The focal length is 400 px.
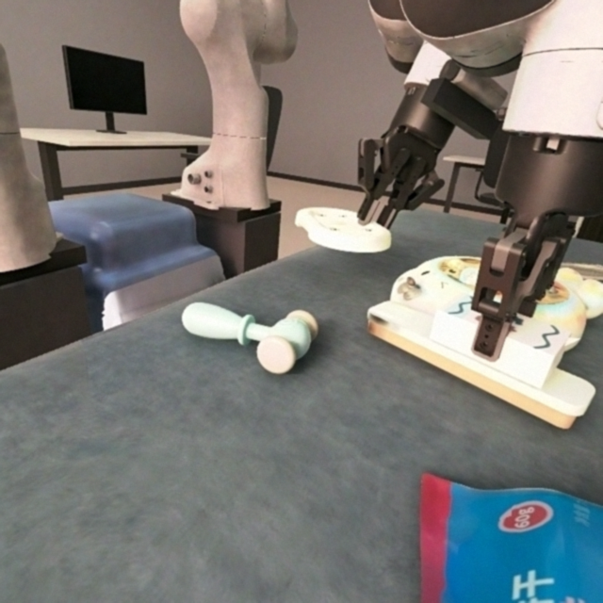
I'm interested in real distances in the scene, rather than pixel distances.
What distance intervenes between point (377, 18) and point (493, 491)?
52.8 centimetres

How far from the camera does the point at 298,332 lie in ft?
1.130

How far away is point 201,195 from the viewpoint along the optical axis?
0.860 meters

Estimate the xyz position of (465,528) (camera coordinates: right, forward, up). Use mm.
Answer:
(83, 203, -114)

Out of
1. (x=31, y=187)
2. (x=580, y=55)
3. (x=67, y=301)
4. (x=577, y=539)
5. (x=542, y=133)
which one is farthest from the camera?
(x=67, y=301)

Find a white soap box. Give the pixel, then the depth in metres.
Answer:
(522, 344), 0.310 metres

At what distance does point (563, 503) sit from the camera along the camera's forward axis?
187 millimetres

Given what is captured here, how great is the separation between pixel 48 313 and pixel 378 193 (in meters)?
0.441

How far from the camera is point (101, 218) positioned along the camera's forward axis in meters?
0.627

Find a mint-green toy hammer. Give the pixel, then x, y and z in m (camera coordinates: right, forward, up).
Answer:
(287, 342), at (-0.011, 0.325, -0.033)

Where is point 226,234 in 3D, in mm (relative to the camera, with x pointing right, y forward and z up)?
(-158, 849, 142)

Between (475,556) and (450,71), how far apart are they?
449mm

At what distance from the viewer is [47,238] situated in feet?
1.621

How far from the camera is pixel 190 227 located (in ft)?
2.469

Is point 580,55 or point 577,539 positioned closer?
point 577,539

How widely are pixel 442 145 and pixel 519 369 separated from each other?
0.306 m

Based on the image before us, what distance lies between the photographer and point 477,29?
0.867 feet

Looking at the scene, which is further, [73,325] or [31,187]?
[73,325]

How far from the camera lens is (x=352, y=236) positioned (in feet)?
1.521
